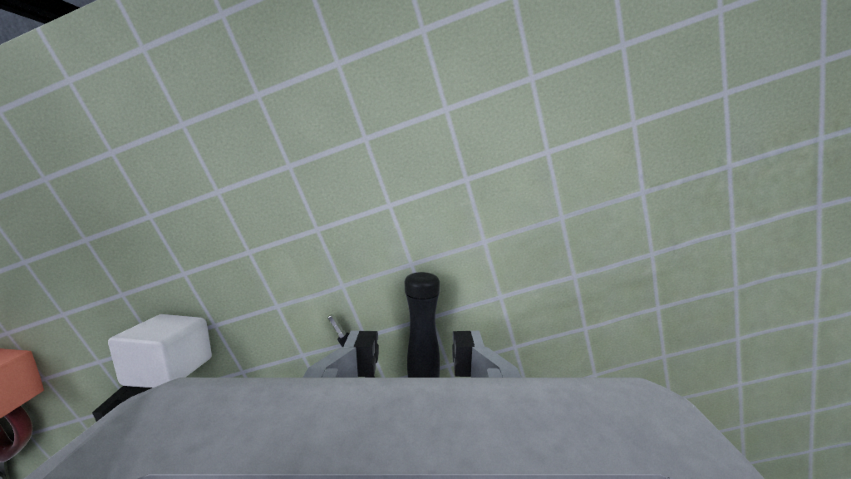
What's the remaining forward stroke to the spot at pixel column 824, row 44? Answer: Approximately 2.2 centimetres.
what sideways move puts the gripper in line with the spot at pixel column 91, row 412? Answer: 24.6 centimetres to the left.
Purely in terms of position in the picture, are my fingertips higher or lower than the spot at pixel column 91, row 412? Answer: Higher.
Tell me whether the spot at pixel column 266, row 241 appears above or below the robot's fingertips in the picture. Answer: Above.
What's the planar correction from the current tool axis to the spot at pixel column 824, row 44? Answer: 20.6 centimetres to the right, 15.5 centimetres up.
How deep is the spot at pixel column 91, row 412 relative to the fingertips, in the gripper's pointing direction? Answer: Approximately 3.3 centimetres.
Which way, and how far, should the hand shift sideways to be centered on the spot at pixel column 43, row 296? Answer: 24.7 centimetres to the left.
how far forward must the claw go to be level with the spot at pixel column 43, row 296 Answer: Approximately 3.2 centimetres.
